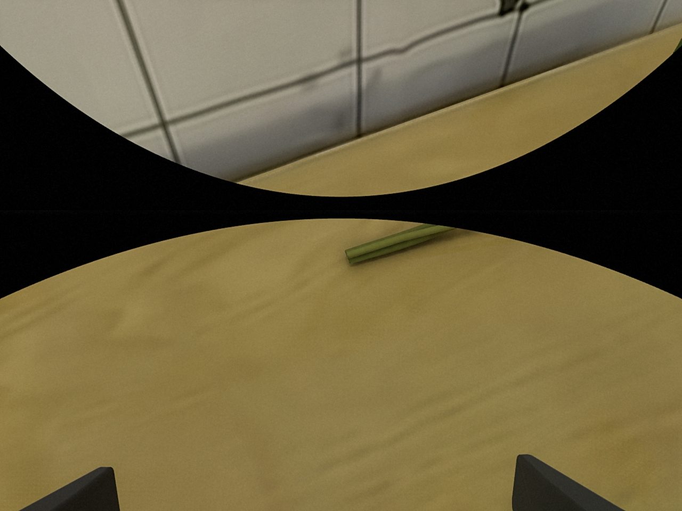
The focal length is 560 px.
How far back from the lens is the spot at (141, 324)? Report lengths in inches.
10.3
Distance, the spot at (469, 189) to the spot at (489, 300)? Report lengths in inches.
10.2
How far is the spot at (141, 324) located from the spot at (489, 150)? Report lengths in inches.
8.5
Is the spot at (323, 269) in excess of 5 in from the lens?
yes
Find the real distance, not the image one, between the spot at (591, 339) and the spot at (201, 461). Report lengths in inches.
7.0
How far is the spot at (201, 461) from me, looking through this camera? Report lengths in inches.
8.8
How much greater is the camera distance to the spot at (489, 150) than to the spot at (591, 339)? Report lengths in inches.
3.0
